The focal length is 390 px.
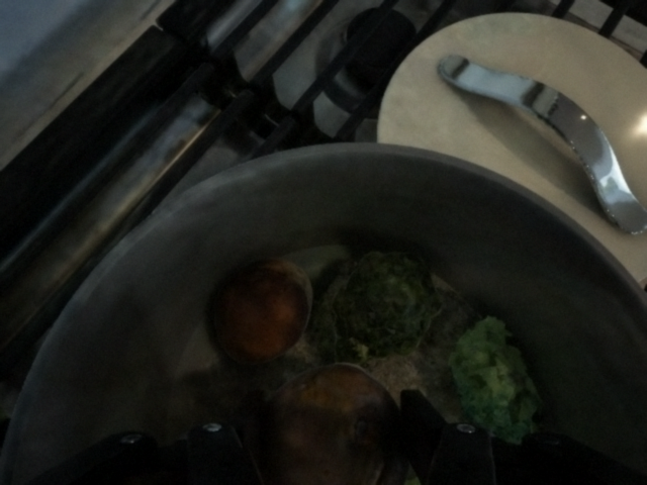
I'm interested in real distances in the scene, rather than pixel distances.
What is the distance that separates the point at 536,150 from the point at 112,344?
251 mm

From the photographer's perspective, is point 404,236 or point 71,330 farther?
point 404,236

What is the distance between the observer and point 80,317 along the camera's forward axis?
0.384ft

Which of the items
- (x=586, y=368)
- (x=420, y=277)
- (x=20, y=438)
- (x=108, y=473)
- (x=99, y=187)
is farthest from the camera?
(x=99, y=187)

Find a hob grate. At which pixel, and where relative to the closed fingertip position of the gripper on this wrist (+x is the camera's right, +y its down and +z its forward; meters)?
(193, 26), offset (-0.094, -0.218, 0.124)

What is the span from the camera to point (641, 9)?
289 millimetres

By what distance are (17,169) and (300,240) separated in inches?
7.31

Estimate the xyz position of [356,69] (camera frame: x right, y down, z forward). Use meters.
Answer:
(0.027, -0.144, 0.323)

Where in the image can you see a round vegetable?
(274,314)

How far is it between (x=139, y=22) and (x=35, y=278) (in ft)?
0.726

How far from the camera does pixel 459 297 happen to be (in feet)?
0.697

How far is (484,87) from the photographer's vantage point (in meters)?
0.238

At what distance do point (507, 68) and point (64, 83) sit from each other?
1.072ft

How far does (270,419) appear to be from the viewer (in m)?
0.133

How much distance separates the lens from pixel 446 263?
0.207 m

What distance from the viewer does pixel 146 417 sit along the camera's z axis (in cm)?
18.2

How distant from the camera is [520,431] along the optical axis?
157 millimetres

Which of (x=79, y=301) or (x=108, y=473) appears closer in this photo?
(x=108, y=473)

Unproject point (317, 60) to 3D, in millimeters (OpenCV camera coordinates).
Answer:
(-5, -161, 345)
